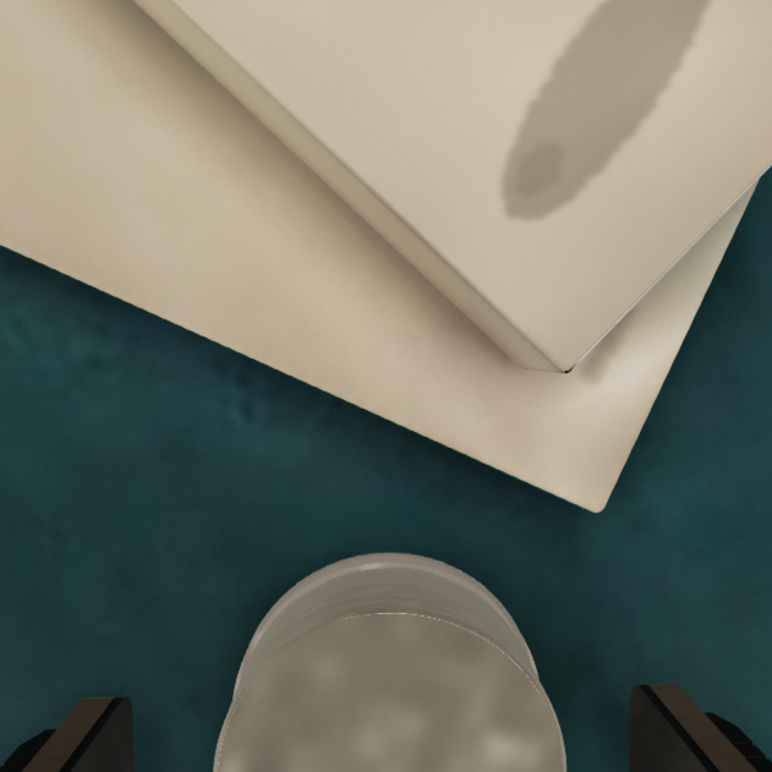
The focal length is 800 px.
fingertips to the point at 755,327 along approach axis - 1.9 centimetres
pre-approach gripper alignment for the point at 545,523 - right: 3.3 centimetres, then up: 3.3 centimetres
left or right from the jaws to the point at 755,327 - right
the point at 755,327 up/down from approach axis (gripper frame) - up: 7.2 centimetres
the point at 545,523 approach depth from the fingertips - 1.9 centimetres
